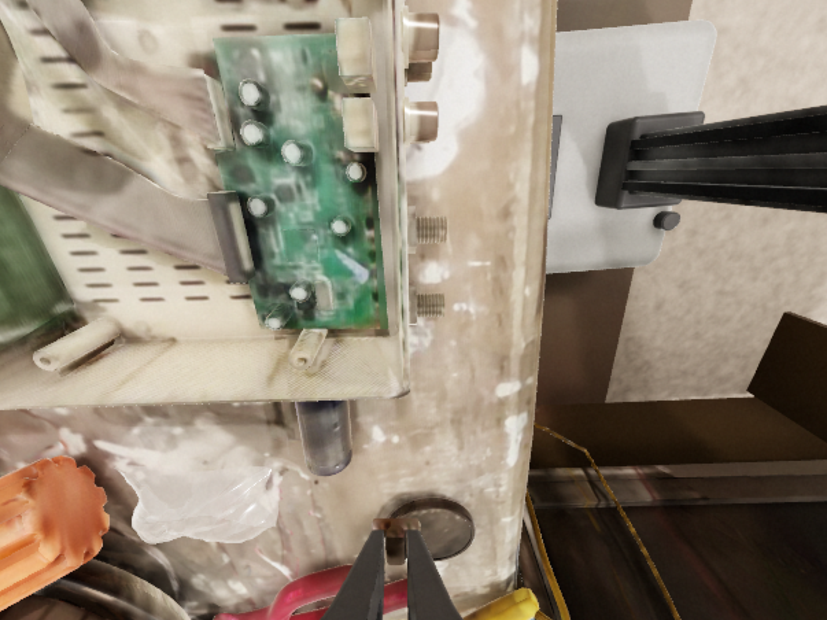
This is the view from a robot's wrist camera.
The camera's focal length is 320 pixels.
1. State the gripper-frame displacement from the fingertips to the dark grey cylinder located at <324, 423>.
3.1 centimeters to the left; 1.6 centimeters up; 4.1 centimeters forward.
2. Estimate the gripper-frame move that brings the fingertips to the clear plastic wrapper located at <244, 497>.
8.0 centimeters to the left; 3.9 centimeters down; 6.5 centimeters forward.
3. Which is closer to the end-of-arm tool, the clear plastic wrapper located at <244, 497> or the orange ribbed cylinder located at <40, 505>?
The clear plastic wrapper.
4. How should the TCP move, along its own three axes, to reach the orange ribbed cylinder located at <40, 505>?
15.1 centimeters to the left; 1.9 centimeters down; 3.7 centimeters forward.
